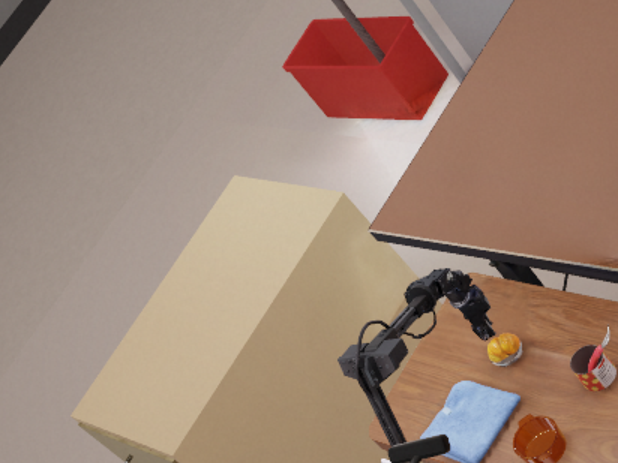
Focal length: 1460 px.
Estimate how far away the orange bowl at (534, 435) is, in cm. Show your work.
Real span: about 8.4 cm
Opposite edges: (521, 458), (556, 423)
Span in pixels = sqrt((556 - 521)^2 + (458 - 423)^2) = 49 px
Depth = focal length * real span / span in pixels = 1460 * 8.4 / 49 = 250.3 cm
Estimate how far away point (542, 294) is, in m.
2.710
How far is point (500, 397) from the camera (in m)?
2.595
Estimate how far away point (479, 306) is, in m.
2.558
